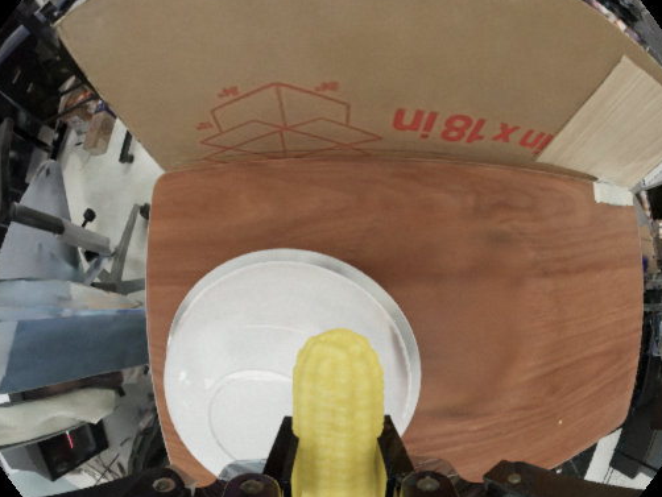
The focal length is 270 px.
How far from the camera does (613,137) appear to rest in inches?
5.93

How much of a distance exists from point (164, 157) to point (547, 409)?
451 mm

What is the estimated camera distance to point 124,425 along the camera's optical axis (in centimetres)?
87.2

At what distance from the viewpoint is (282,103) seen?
17.1cm

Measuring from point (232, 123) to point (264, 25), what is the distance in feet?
0.288

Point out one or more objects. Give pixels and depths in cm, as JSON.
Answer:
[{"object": "yellow toy corn", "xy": [352, 402], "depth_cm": 6.4}]

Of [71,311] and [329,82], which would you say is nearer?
[329,82]

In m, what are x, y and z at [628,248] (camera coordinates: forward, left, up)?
(0.199, -0.381, 0.000)

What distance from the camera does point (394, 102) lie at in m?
0.170

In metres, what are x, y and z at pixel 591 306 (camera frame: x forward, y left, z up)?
(0.192, -0.278, -0.062)

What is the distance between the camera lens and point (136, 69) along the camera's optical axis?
118 millimetres

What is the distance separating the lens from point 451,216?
204 mm

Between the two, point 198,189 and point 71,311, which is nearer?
point 198,189

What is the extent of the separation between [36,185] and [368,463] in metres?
1.004

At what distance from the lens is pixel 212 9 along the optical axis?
3.73 inches

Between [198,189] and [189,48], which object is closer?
[189,48]

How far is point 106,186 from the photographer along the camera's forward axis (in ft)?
3.351

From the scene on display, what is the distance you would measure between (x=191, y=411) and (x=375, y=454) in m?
0.111
